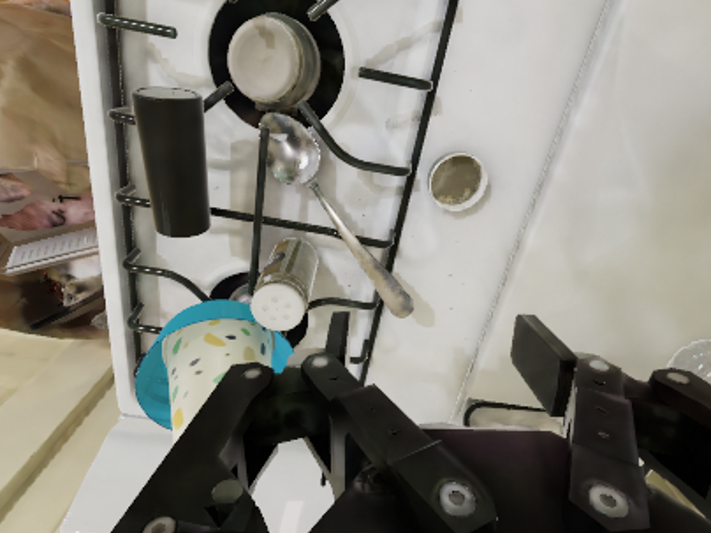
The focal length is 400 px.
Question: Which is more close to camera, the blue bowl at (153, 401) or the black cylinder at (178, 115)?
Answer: The black cylinder

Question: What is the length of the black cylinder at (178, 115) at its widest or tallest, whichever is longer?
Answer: Approx. 9.6 centimeters

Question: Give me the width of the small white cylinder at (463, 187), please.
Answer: Approx. 4.5 centimeters

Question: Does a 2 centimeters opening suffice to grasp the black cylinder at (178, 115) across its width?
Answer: No

